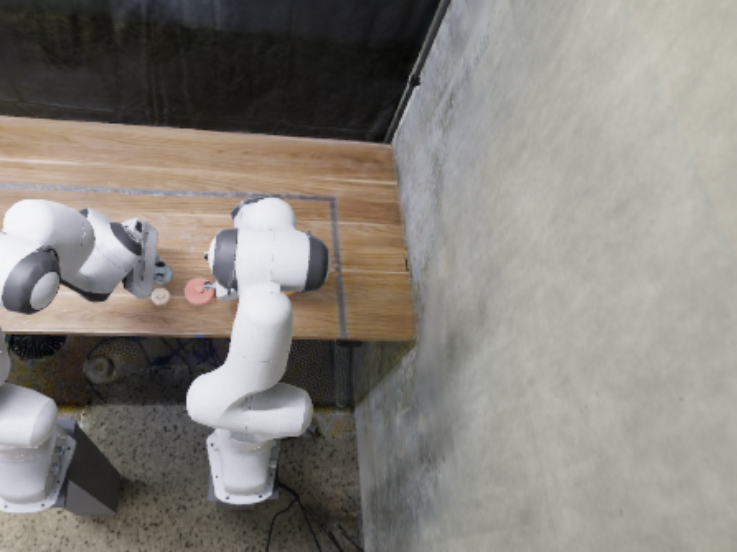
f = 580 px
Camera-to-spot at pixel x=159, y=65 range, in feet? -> 5.4
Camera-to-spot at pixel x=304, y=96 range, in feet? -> 6.0
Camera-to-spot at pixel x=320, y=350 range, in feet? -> 8.4
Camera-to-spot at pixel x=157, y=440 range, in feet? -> 7.3
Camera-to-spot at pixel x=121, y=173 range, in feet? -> 5.7
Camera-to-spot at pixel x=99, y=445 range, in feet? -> 7.1
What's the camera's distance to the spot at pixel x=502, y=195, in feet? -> 4.2
